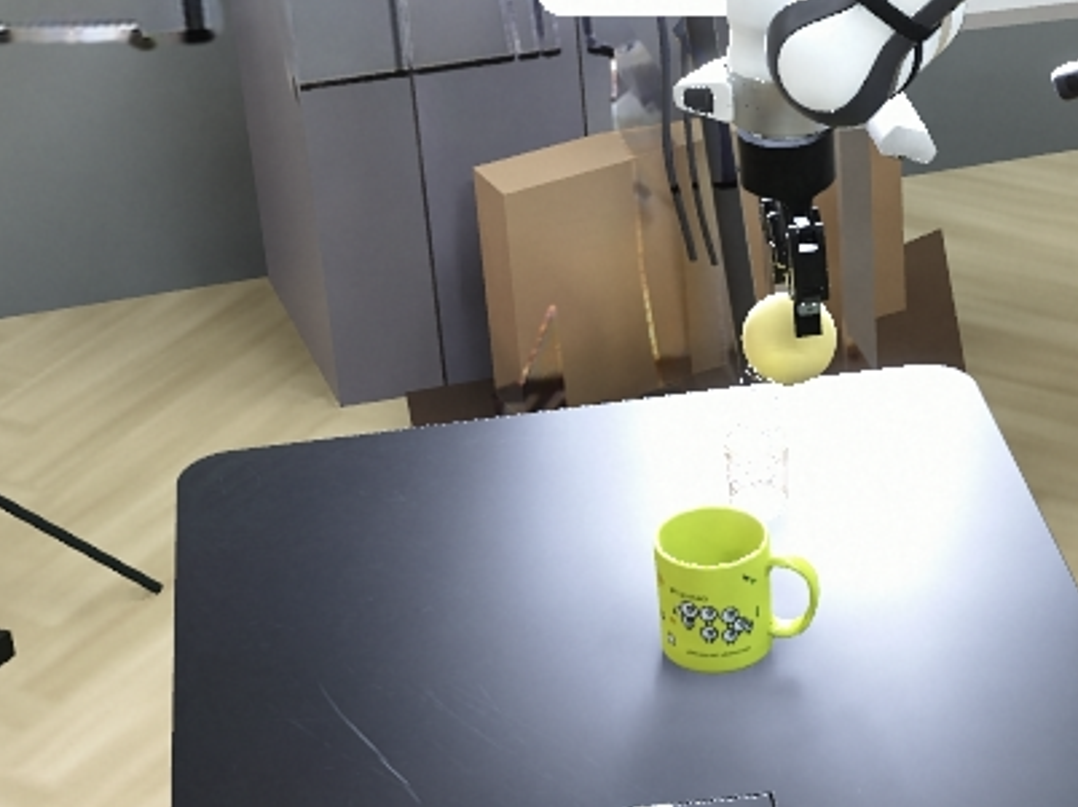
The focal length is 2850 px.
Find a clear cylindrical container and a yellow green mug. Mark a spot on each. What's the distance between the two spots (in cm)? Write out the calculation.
Clear cylindrical container: at (768, 451), depth ≈ 226.7 cm
Yellow green mug: at (714, 569), depth ≈ 207.2 cm
Offset in the image plane ≈ 9.0 cm
Depth offset = 226.7 - 207.2 = 19.5 cm
Distance = √(offset in the image plane² + depth offset²) = √(9.0² + 19.5²) = 21.5 cm
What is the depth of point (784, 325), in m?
2.231
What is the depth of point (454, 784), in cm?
202.4
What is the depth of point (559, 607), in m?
2.213
